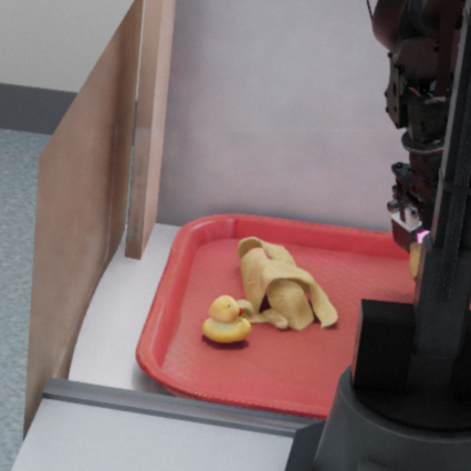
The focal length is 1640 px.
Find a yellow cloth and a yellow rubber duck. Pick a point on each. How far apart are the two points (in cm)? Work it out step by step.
Yellow cloth: pixel (261, 272), depth ≈ 119.4 cm
Yellow rubber duck: pixel (221, 328), depth ≈ 114.9 cm
Gap across the image ≈ 5.1 cm
Depth gap = 119.4 - 114.9 = 4.5 cm
Straight-line distance = √(gap across the image² + depth gap²) = √(5.1² + 4.5²) = 6.8 cm
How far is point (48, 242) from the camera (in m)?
1.027
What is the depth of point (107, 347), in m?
1.157
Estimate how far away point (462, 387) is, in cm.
92.2
